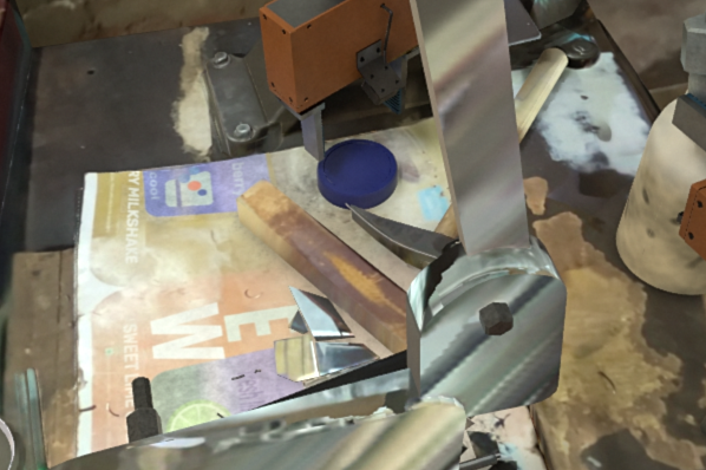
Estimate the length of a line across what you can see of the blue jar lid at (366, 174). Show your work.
Physical size ≈ 8.1 cm
Edge pixels: (316, 174), (397, 174)
Apparent size = 397 - 316 = 81 px
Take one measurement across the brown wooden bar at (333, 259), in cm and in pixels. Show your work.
Physical size ≈ 4.9 cm
Edge pixels: (312, 284), (347, 244)
Apparent size = √((347 - 312)² + (284 - 244)²) = 53 px
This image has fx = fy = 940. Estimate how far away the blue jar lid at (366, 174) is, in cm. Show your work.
Depth = focal length · physical size / apparent size = 940 · 8.1 / 81 = 94.0 cm
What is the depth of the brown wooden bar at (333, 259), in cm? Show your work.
Depth = focal length · physical size / apparent size = 940 · 4.9 / 53 = 86.9 cm
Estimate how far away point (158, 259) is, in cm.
92.4
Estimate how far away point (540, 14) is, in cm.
97.1
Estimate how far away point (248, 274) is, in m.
0.898
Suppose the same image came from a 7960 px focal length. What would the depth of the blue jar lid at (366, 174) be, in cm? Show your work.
Depth = focal length · physical size / apparent size = 7960 · 8.1 / 81 = 796.0 cm
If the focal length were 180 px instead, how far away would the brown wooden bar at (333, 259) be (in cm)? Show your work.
Depth = focal length · physical size / apparent size = 180 · 4.9 / 53 = 16.6 cm
